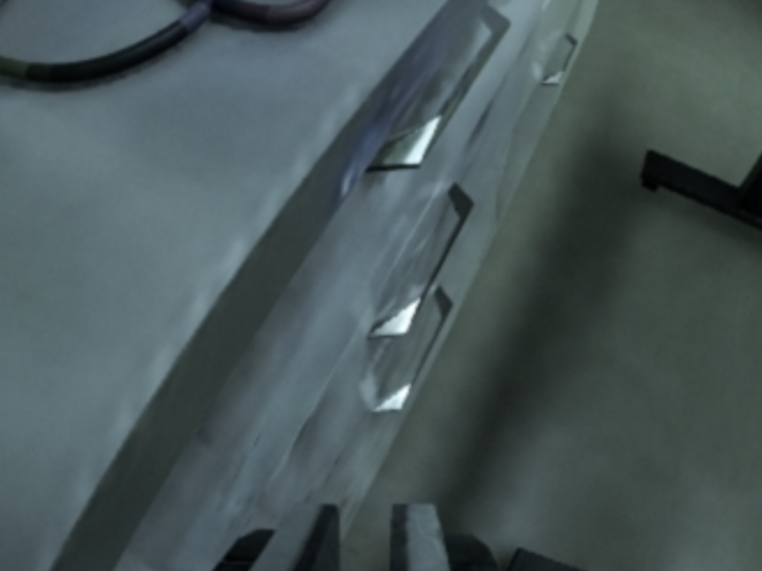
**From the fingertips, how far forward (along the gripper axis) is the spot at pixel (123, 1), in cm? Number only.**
13.6

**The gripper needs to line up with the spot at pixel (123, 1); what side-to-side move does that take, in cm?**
13.1 to the left

